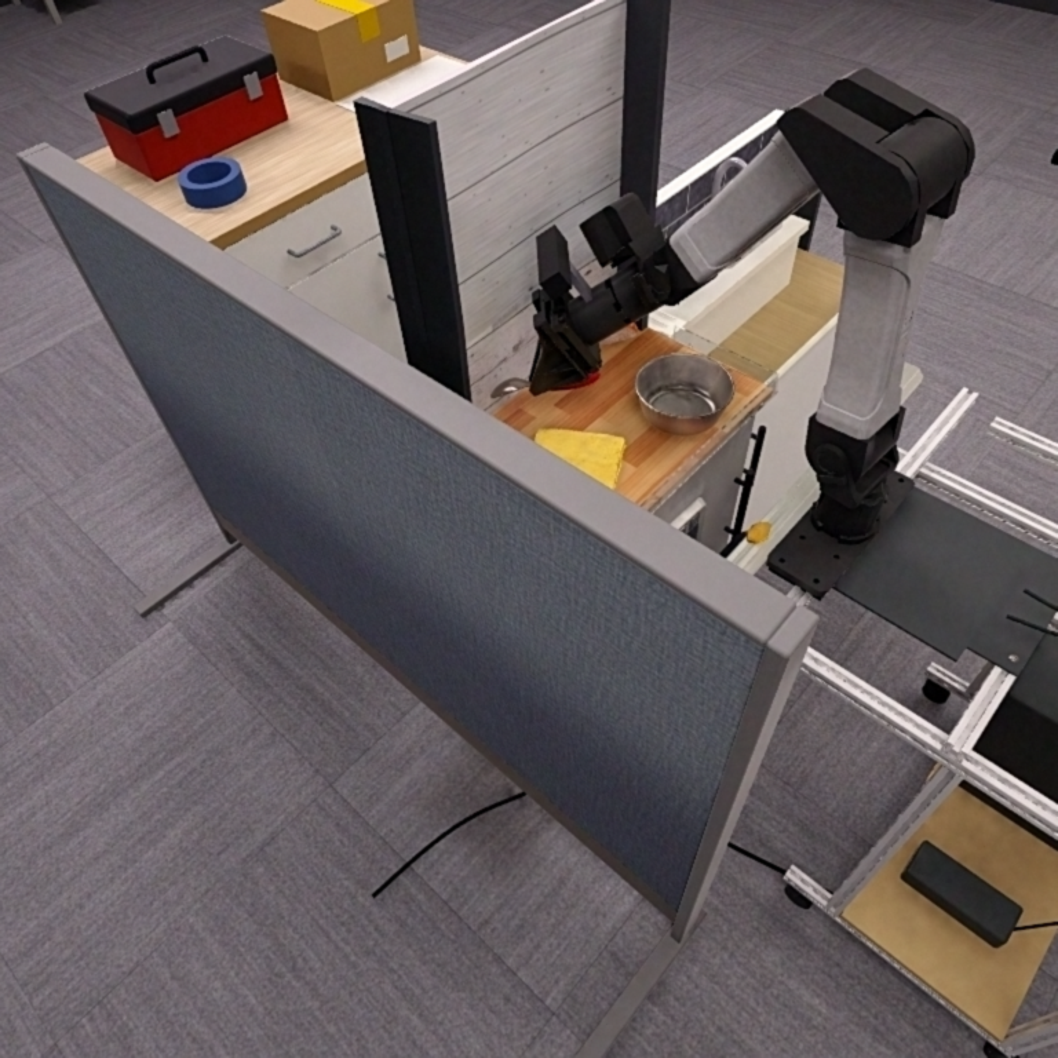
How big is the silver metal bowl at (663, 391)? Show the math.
Physical span: about 11.8 cm
Opposite edges: (638, 394), (734, 394)
Apparent span = 734 - 638 = 96 px
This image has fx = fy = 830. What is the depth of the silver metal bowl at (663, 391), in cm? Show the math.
Distance from the camera = focal length * physical span / apparent span = 830 * 11.8 / 96 = 102.0 cm
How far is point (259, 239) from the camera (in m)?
1.425
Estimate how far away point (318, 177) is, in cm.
146.4
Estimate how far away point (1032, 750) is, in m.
1.082
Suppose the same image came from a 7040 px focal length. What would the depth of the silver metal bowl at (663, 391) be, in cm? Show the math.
Distance from the camera = focal length * physical span / apparent span = 7040 * 11.8 / 96 = 865.3 cm
